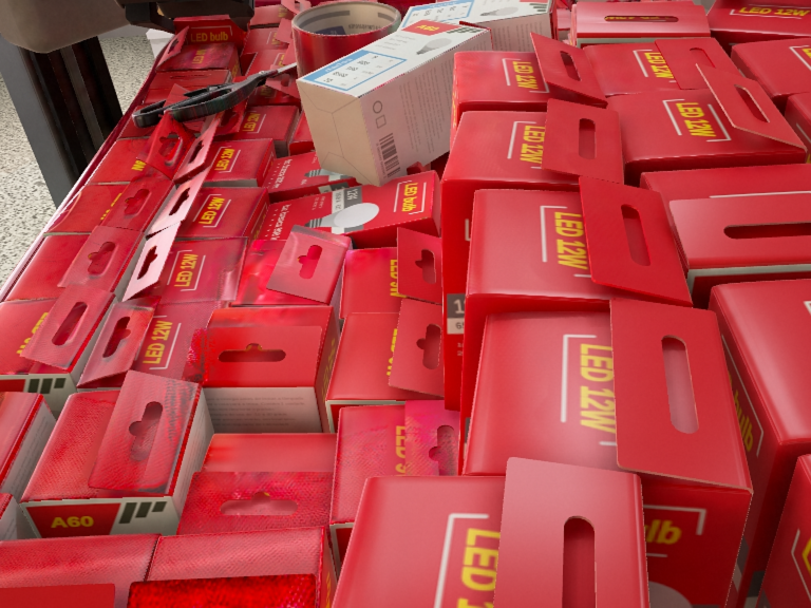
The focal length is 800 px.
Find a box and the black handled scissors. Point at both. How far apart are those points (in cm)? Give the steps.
Box: pixel (394, 94), depth ≈ 45.2 cm
Black handled scissors: pixel (237, 91), depth ≈ 55.0 cm
Gap across the image ≈ 11.3 cm
Depth gap = 55.0 - 45.2 = 9.8 cm
Total distance = √(gap across the image² + depth gap²) = √(11.3² + 9.8²) = 15.0 cm
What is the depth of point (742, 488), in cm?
15.8
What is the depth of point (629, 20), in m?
0.38
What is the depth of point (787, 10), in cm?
37.4
